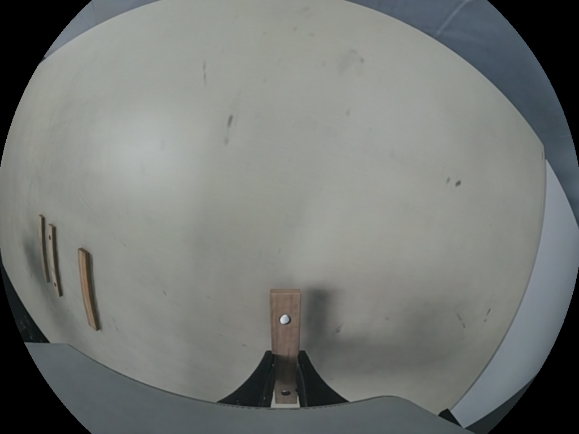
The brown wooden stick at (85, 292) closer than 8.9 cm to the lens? No
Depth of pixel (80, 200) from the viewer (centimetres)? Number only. 13.6
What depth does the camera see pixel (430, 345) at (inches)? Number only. 5.8
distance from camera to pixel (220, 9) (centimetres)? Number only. 12.0
